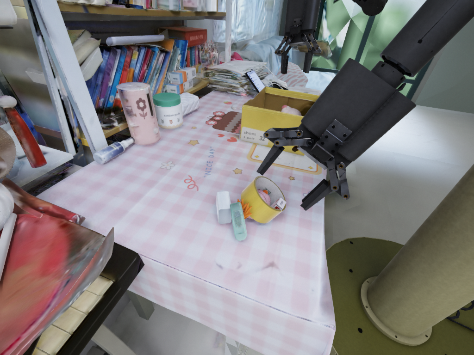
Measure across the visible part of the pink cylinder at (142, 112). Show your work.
Real size: about 8.2 cm
Edge pixels: (125, 116), (155, 110)
Size in the image = sqrt((155 - 125)^2 + (116 - 110)^2) = 31 px
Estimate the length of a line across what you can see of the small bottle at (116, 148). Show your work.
Real size: about 12.4 cm
Edge pixels: (94, 160), (134, 139)
Size in the image = sqrt((134 - 94)^2 + (160 - 139)^2) = 45 px
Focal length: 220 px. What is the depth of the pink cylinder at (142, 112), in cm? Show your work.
Distance = focal length * real size / size in the image = 220 * 8.2 / 31 = 58.2 cm
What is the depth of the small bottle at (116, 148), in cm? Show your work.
Distance = focal length * real size / size in the image = 220 * 12.4 / 45 = 60.6 cm
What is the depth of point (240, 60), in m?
1.226
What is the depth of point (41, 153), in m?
0.453
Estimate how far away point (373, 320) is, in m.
0.635
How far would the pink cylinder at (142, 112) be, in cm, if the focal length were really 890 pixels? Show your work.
Distance = focal length * real size / size in the image = 890 * 8.2 / 31 = 235.4 cm
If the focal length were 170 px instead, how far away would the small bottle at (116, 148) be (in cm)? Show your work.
Distance = focal length * real size / size in the image = 170 * 12.4 / 45 = 46.8 cm
